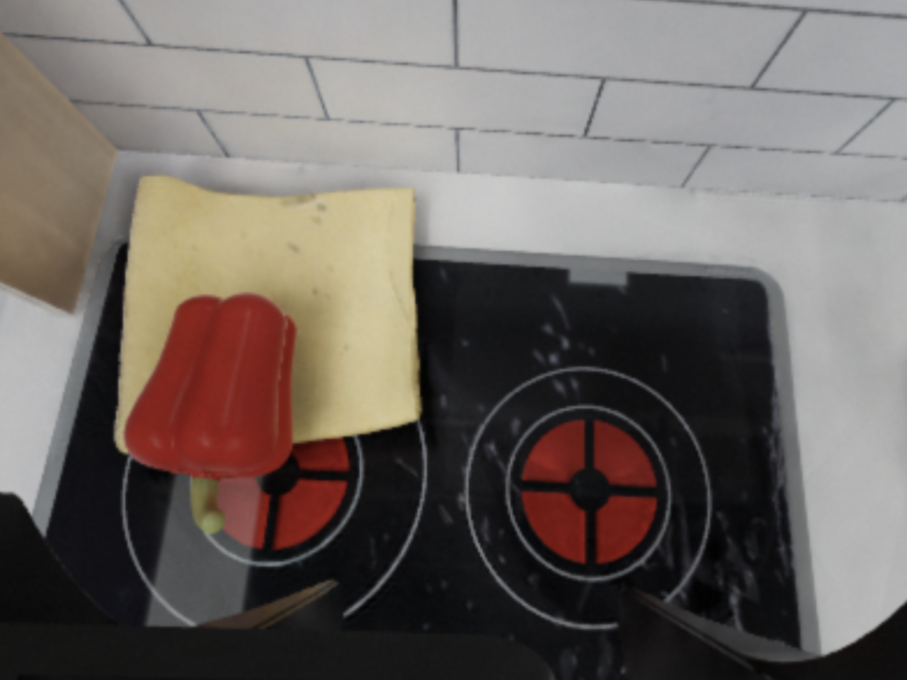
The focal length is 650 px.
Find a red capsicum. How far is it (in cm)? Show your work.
Location: (247, 358)
Endpoints: (191, 475), (269, 299)
Span in pixels = √((269 − 191)² + (475 − 299)²) = 193 px
Actual span ≈ 5.8 cm
Depth = focal length × actual span ÷ span in pixels = 650 × 5.8 ÷ 193 = 19.5 cm
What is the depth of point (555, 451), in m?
0.242
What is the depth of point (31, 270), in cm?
22.7
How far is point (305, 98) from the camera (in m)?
0.234
